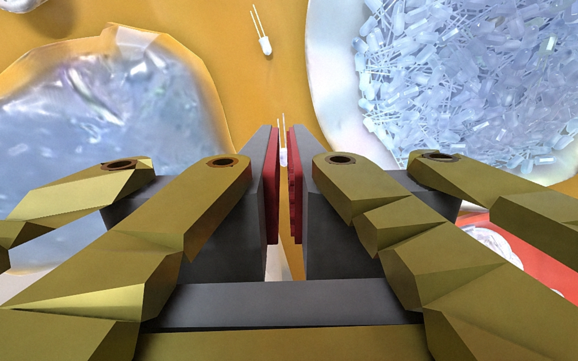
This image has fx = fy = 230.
Along the viewing direction, how far away is the led seen at (543, 49)? [inches] 4.3
For this image, determine the depth of the spot at (171, 238). [inches] 1.0
The spot at (569, 165) is how far from the camera? [inches] 5.5
What is the distance between the camera and the spot at (3, 159)? [inches] 4.8
From this vantage point, how far off is the spot at (517, 87)? [inches] 4.6
